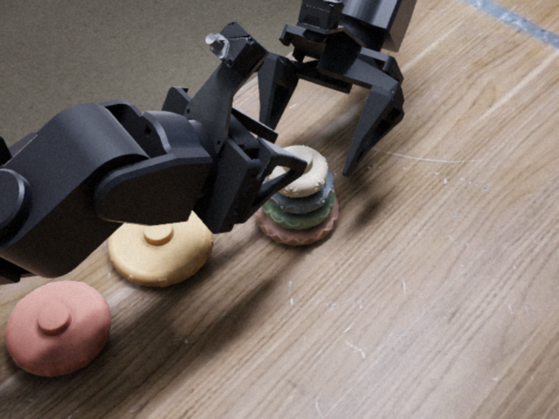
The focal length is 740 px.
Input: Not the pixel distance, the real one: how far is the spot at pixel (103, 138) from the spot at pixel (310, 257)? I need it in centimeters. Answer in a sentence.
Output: The estimated distance from the spot at pixel (310, 257) to the spot at pixel (103, 138) is 25.4 centimetres.
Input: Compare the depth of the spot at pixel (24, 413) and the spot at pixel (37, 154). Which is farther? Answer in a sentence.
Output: Seen from the camera, of the spot at pixel (24, 413) and the spot at pixel (37, 154) the further one is the spot at pixel (24, 413).
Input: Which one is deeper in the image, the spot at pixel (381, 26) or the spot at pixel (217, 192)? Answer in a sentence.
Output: Of the spot at pixel (217, 192) and the spot at pixel (381, 26), the more distant from the viewpoint is the spot at pixel (381, 26).
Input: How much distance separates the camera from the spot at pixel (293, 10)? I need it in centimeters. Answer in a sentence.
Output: The distance between the camera and the spot at pixel (293, 10) comes out to 226.8 centimetres.
